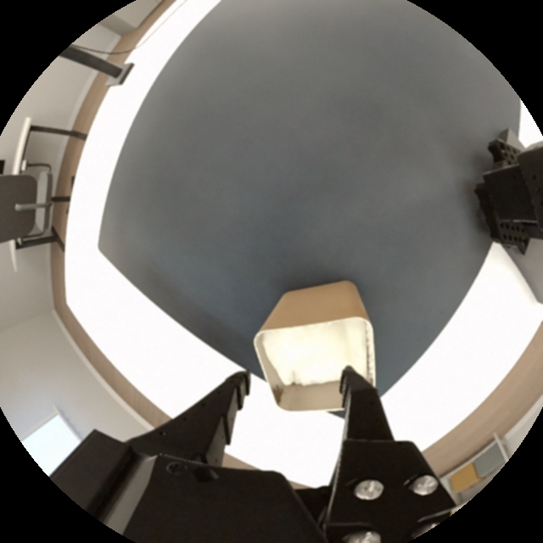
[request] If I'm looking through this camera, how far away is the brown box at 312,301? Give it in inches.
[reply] 6.1 in
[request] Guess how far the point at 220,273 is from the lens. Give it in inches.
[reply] 8.5 in
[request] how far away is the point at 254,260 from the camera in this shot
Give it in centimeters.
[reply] 20.3 cm
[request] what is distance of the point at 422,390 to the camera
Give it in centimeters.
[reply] 18.4 cm
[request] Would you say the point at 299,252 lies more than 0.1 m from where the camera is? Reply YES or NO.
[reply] YES
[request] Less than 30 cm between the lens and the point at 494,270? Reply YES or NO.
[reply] YES
